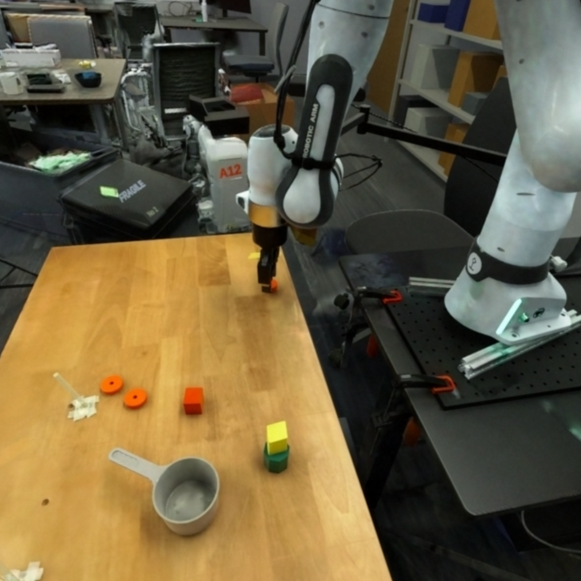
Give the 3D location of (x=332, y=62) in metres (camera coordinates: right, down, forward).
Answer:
(0.057, -0.311, 0.541)

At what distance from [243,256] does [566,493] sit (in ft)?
2.615

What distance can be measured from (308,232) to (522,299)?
391 millimetres

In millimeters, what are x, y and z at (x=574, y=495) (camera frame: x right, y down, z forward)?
(385, 279, 539)

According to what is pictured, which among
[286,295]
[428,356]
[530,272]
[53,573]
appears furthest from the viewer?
[286,295]

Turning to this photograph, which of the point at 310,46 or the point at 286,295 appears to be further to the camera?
the point at 286,295

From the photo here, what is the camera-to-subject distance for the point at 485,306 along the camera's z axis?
0.691m

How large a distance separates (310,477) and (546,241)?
50.6 centimetres

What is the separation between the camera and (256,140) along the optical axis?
0.687 metres

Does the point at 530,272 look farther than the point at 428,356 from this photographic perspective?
No

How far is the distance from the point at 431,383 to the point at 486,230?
0.268 meters

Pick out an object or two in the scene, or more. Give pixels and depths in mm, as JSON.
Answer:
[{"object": "red toy cube", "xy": [193, 401], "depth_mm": 657}, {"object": "orange ring", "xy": [134, 401], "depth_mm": 678}, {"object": "white peg stand", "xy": [87, 408], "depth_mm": 672}, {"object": "green toy block", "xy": [278, 464], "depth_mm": 583}, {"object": "yellow toy block", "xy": [280, 440], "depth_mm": 568}, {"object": "grey measuring scoop", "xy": [183, 502], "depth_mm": 563}]

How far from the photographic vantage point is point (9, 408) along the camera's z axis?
2.197ft

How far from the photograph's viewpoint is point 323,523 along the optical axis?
0.552m

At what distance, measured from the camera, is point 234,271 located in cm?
99.2

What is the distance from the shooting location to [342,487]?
591 mm

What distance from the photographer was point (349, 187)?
0.903 meters

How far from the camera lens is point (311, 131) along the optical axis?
23.01 inches
